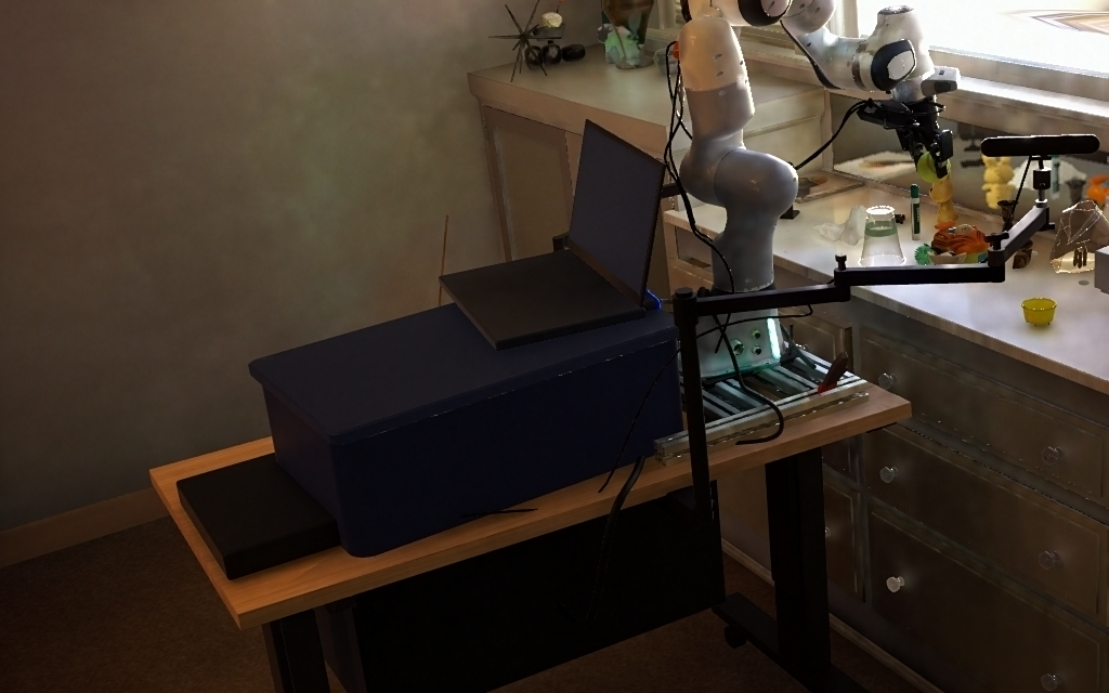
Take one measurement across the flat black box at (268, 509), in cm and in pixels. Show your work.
Physical size ≈ 18.7 cm
Edge pixels: (198, 532), (311, 496)
Size in pixels = √((311 − 198)² + (532 − 496)²) = 119 px
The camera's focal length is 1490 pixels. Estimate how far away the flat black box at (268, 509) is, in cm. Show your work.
Depth = focal length × physical size / size in pixels = 1490 × 18.7 / 119 = 234.1 cm
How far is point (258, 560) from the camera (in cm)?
226.8
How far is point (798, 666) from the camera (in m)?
3.036
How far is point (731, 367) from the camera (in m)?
2.709
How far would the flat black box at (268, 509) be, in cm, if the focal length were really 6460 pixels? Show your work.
Depth = focal length × physical size / size in pixels = 6460 × 18.7 / 119 = 1015.1 cm
